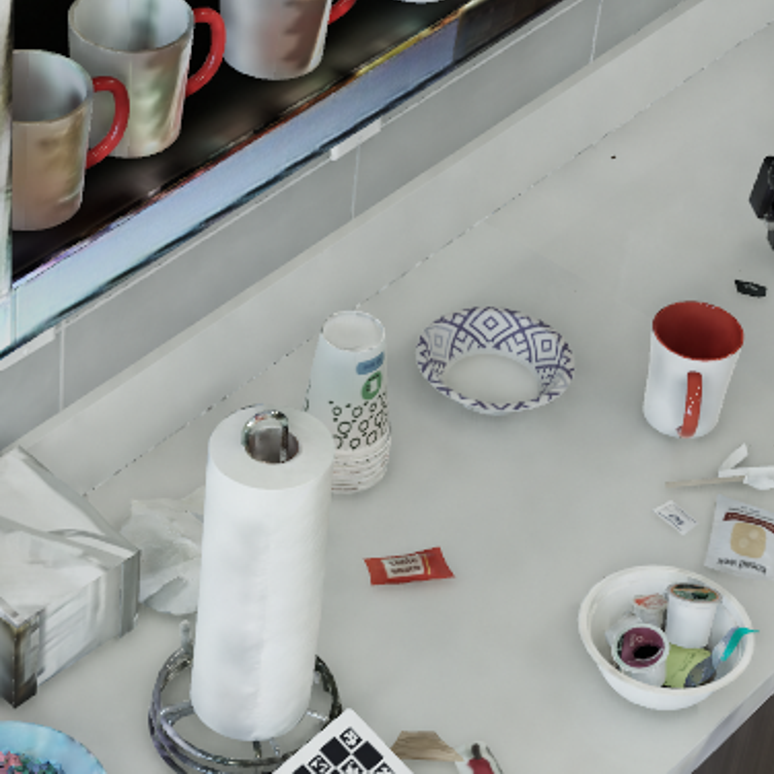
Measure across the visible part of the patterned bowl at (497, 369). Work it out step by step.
True size: about 15.6 cm
Opposite edges: (415, 361), (574, 361)
Apparent size = 574 - 415 = 159 px
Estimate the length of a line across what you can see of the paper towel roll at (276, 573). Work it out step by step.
True size: about 9.8 cm
Opposite edges: (201, 568), (324, 577)
Apparent size = sqrt((324 - 201)^2 + (577 - 568)^2) = 123 px
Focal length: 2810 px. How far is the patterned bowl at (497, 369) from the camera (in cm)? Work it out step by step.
Distance from the camera = focal length * true size / apparent size = 2810 * 15.6 / 159 = 275.7 cm
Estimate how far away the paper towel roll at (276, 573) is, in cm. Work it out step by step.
Distance from the camera = focal length * true size / apparent size = 2810 * 9.8 / 123 = 223.9 cm
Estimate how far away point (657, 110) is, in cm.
317.6
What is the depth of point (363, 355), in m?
2.543
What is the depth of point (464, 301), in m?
2.869
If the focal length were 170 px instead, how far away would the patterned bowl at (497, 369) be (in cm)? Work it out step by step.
Distance from the camera = focal length * true size / apparent size = 170 * 15.6 / 159 = 16.7 cm
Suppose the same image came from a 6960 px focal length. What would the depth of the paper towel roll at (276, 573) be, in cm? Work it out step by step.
Distance from the camera = focal length * true size / apparent size = 6960 * 9.8 / 123 = 554.5 cm
